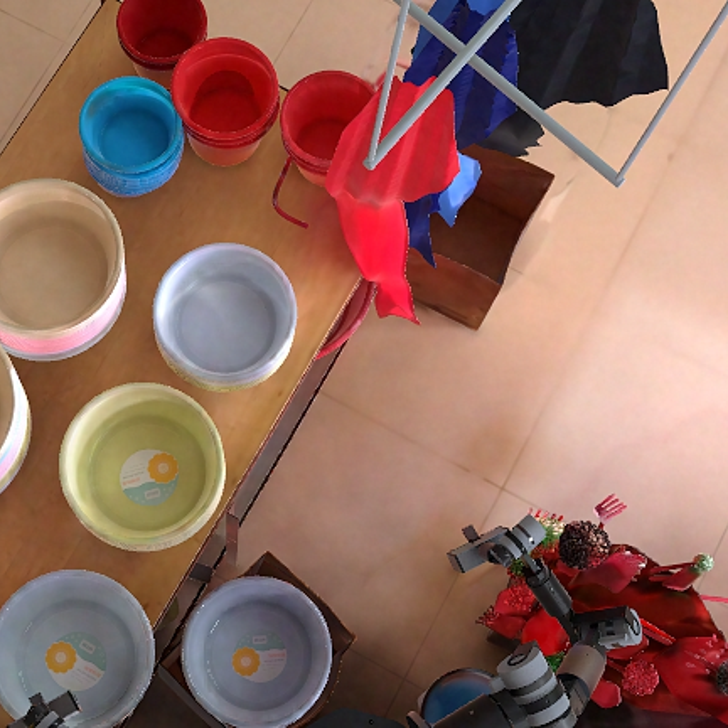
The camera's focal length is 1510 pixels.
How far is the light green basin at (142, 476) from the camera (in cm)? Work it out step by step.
Actual size: about 36.4 cm
Edge pixels: (59, 464), (224, 464)
Apparent size = 224 - 59 = 165 px
Distance from the camera = focal length * actual size / apparent size = 1510 * 36.4 / 165 = 333.1 cm
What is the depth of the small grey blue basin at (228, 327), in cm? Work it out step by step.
Actual size: about 32.4 cm
Edge pixels: (153, 312), (296, 312)
Apparent size = 296 - 153 = 143 px
Distance from the camera = focal length * actual size / apparent size = 1510 * 32.4 / 143 = 342.1 cm
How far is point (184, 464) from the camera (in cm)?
345.4
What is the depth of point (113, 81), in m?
3.53
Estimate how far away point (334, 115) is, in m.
3.71
